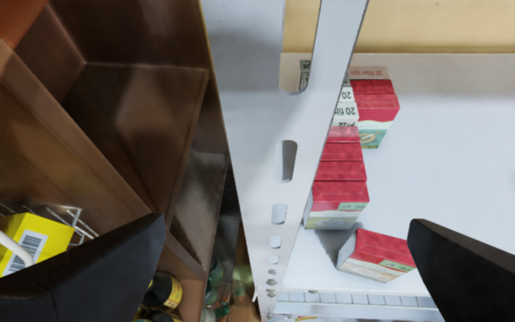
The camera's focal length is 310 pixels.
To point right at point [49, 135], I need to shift 153 mm to the left and 9 mm up.
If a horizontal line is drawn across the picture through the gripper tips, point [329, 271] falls below it.
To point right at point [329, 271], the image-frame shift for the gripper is down.
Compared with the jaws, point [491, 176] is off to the right.
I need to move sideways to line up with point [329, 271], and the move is 68 mm to the right.
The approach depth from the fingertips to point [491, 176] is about 292 mm.
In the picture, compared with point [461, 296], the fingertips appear higher.
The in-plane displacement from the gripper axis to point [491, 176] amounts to 293 mm to the right and 89 mm down.
